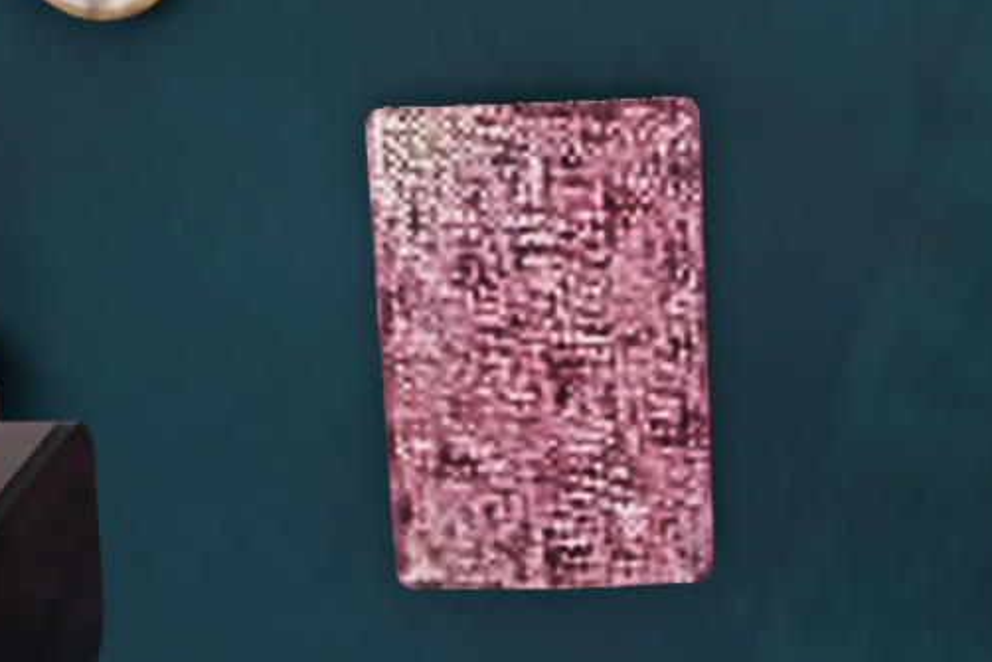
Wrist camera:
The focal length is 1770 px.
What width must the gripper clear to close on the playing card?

57 millimeters

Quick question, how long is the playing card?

87 millimeters

